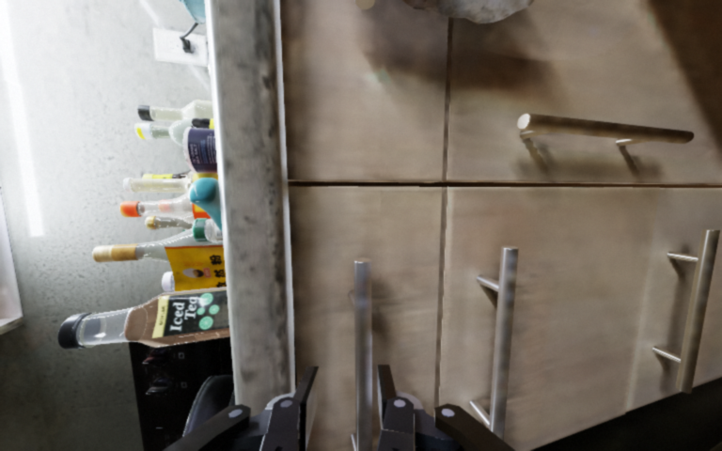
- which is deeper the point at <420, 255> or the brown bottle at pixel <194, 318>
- The brown bottle at pixel <194, 318>
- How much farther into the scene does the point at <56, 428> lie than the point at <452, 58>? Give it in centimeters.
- 41.9 centimetres
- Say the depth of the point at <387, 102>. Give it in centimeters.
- 18.3 centimetres
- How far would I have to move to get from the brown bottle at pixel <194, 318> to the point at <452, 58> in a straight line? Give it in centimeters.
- 38.6 centimetres
